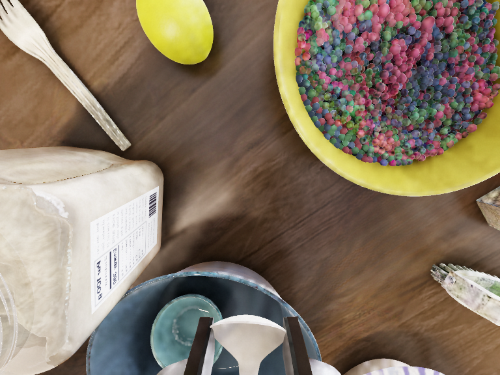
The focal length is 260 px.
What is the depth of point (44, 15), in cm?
20.2
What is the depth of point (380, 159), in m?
0.185
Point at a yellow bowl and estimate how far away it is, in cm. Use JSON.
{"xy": [456, 172], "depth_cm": 16.5}
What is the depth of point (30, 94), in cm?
21.4
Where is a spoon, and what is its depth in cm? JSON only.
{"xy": [247, 334], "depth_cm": 13.8}
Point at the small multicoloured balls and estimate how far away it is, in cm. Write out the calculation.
Pixel: (416, 95)
Edge pixels: (407, 89), (424, 108)
Size in the image = sqrt((424 - 407)^2 + (108 - 89)^2) = 25 px
Real size: about 1.8 cm
Distance = focal length * real size / size in the image = 260 * 1.8 / 25 = 18.7 cm
